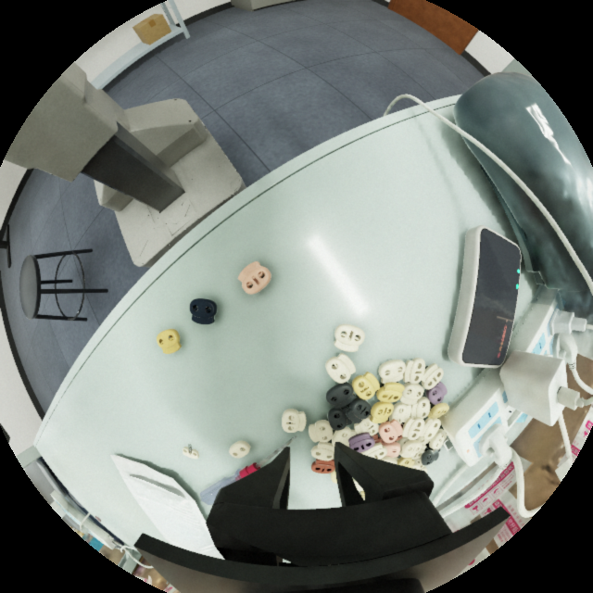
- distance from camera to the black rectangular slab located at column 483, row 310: 0.12 m
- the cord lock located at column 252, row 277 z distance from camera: 0.14 m
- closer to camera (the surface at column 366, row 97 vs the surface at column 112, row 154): the surface at column 112, row 154
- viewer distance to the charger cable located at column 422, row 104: 0.11 m
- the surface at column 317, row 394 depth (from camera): 0.14 m
